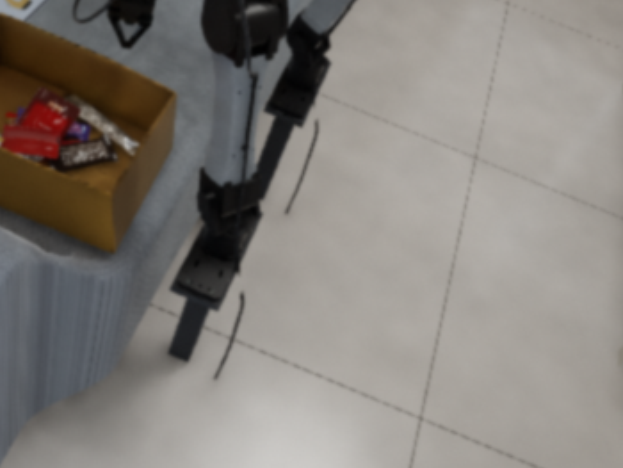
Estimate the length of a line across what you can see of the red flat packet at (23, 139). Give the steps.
Physical size ≈ 8.3 cm
Endpoints: (1, 137), (58, 144)
Apparent size = √((58 - 1)² + (144 - 137)²) = 57 px
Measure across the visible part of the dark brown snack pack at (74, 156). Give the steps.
Physical size ≈ 10.5 cm
Endpoints: (50, 162), (112, 147)
Apparent size = √((112 - 50)² + (162 - 147)²) = 64 px
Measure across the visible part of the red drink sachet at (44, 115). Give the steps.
Physical size ≈ 6.9 cm
Endpoints: (28, 105), (67, 130)
Apparent size = √((67 - 28)² + (130 - 105)²) = 46 px
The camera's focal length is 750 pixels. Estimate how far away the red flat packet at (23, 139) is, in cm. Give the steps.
Distance from the camera = focal length · physical size / apparent size = 750 · 8.3 / 57 = 109.2 cm
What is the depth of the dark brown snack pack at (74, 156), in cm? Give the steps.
Distance from the camera = focal length · physical size / apparent size = 750 · 10.5 / 64 = 123.0 cm
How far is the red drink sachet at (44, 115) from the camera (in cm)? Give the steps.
Distance from the camera = focal length · physical size / apparent size = 750 · 6.9 / 46 = 112.5 cm
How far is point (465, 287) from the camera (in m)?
1.708
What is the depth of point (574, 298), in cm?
176.4
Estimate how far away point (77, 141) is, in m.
1.194
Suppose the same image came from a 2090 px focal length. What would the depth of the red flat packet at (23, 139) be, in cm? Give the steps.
Distance from the camera = focal length · physical size / apparent size = 2090 · 8.3 / 57 = 304.3 cm
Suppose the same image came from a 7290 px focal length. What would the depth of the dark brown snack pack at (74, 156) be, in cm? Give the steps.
Distance from the camera = focal length · physical size / apparent size = 7290 · 10.5 / 64 = 1196.0 cm
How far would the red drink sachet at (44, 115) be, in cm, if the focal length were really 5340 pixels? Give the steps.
Distance from the camera = focal length · physical size / apparent size = 5340 · 6.9 / 46 = 801.0 cm
